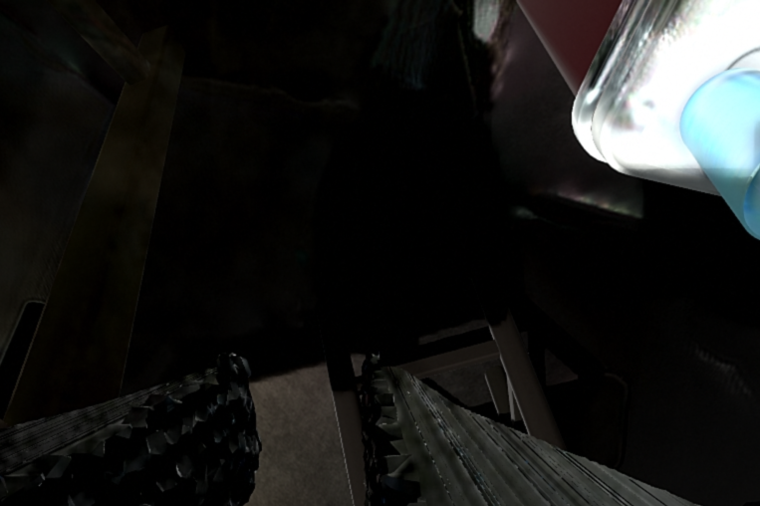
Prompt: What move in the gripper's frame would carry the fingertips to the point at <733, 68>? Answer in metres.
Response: Move the gripper 0.222 metres to the right, 0.038 metres up and 0.303 metres forward.

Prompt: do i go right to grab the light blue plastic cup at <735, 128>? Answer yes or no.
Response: yes

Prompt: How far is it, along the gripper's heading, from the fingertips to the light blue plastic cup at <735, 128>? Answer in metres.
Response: 0.249 metres along the approach axis.

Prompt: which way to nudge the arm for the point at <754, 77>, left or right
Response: I'm going with right.

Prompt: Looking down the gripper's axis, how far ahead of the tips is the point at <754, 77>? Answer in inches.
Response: About 11.0 inches along the axis.

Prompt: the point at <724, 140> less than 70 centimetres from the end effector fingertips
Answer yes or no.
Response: yes

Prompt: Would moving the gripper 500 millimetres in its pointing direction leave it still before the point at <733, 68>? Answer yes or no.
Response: no

